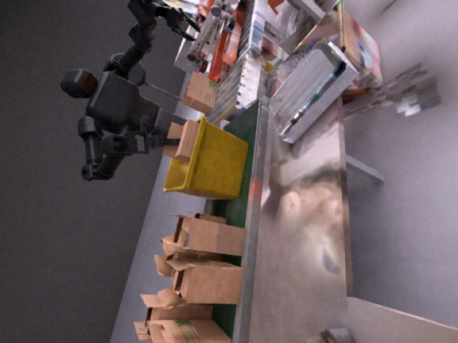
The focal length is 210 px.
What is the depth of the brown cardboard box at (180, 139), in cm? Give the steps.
Actual size ~ 19.1 cm
Edge pixels: (175, 158), (186, 120)
Size in pixels = sqrt((186 - 175)**2 + (158 - 120)**2) = 40 px
Depth = focal length * actual size / size in pixels = 210 * 19.1 / 40 = 100.3 cm
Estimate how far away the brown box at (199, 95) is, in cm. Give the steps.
Actual size ~ 20.8 cm
Edge pixels: (193, 108), (208, 78)
Size in pixels = sqrt((208 - 193)**2 + (108 - 78)**2) = 34 px
Depth = focal length * actual size / size in pixels = 210 * 20.8 / 34 = 128.5 cm
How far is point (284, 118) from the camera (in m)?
0.88
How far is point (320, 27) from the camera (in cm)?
104.4
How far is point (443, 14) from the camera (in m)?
0.87
